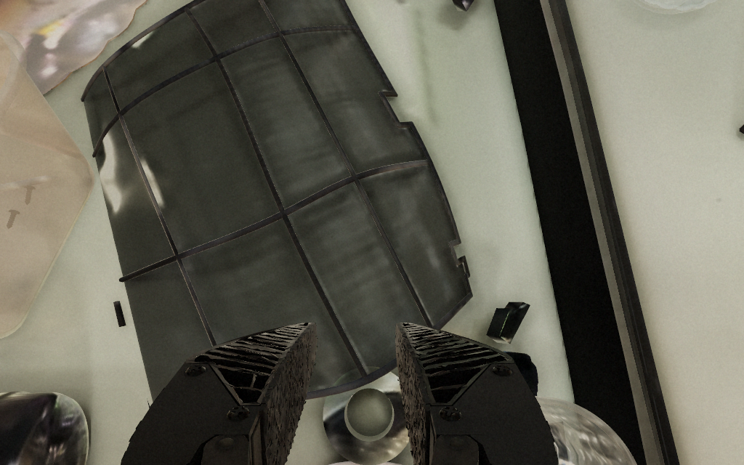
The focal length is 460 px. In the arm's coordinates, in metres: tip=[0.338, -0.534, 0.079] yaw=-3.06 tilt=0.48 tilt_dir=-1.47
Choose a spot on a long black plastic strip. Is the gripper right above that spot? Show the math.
Long black plastic strip: pixel (565, 168)
Where the gripper would land: (362, 346)
Gap right in the picture ~ 0.125 m
Gap up in the picture ~ 0.109 m
Picture right, in the arm's axes = (cos(yaw), sin(yaw)) = (cos(-3.06), sin(-3.06)) = (-0.997, -0.082)
Picture up, in the arm's axes = (-sin(yaw), cos(yaw)) = (0.082, -0.997)
Move = gap right * picture right + gap up * picture up = 0.125 * (-0.997, -0.082) + 0.109 * (0.082, -0.997) = (-0.116, -0.119) m
Goal = tip + move = (0.338, -0.534) + (-0.116, -0.119) = (0.222, -0.653) m
Distance to move = sqrt((-0.116)**2 + (-0.119)**2) = 0.166 m
Lined up (within 0.02 m)? 0.166 >= 0.02, so no
